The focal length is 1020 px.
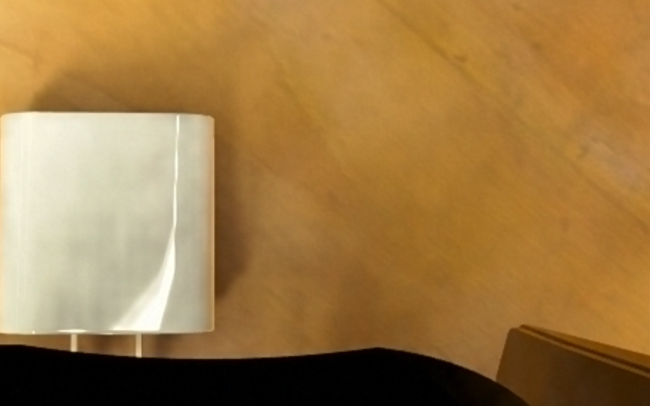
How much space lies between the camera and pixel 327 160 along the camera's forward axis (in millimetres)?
226

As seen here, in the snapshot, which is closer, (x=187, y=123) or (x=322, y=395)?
(x=322, y=395)

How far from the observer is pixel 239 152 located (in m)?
0.22

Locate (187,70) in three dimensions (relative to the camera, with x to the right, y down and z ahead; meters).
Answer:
(-0.030, -0.029, 0.221)

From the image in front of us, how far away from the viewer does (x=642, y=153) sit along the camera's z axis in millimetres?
240

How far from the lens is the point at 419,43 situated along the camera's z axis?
23.1cm

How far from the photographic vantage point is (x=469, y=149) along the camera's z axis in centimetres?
23.2

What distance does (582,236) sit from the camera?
23.6 cm

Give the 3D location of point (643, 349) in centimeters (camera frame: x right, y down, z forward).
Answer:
(7.0, 3.2, 23.8)

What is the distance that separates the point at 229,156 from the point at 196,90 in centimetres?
1.6

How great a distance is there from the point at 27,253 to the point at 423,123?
3.66 inches

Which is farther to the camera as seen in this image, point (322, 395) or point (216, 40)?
point (216, 40)

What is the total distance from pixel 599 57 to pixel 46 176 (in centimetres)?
12.8

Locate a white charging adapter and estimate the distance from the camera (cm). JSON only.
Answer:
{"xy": [105, 189], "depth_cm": 18.9}

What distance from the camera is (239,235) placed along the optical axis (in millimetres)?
222

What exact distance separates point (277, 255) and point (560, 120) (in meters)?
0.07

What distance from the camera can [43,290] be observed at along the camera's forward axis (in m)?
0.19

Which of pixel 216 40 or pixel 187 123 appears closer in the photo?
pixel 187 123
